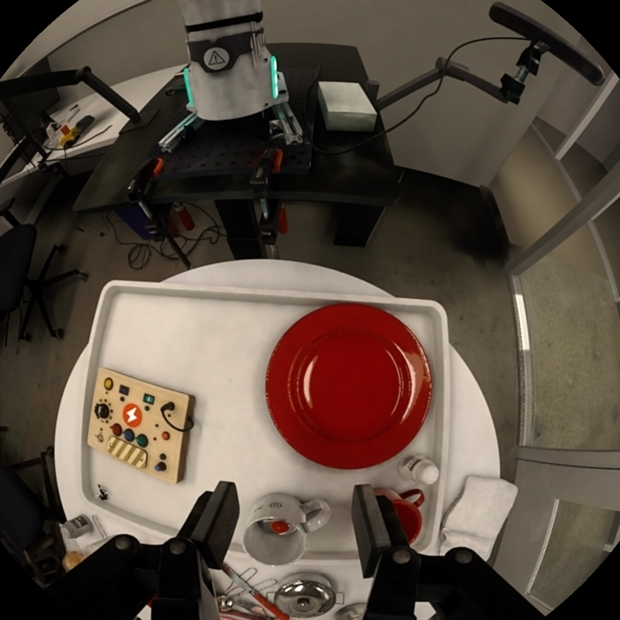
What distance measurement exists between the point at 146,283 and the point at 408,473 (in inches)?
21.14

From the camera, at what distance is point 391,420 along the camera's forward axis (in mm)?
374

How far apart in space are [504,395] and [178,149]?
162.5 cm

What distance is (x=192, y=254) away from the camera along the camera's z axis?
1.311 metres

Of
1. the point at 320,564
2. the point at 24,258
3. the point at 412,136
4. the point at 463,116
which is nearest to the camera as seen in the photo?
the point at 320,564

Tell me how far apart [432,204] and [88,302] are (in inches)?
87.00

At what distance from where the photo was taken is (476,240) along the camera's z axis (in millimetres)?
1410

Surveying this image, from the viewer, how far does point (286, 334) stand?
1.322ft

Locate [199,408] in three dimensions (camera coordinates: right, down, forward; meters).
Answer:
(-0.175, 0.155, 0.378)

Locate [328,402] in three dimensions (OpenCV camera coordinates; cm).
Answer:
(2.8, 14.0, 38.6)

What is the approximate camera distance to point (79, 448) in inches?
12.23

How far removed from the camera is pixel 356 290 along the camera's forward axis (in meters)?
0.458

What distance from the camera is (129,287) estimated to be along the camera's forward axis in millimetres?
421

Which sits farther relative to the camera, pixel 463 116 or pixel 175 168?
pixel 463 116

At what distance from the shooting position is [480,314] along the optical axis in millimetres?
1243

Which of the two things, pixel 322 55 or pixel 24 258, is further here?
pixel 24 258

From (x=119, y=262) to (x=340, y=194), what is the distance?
4.974ft
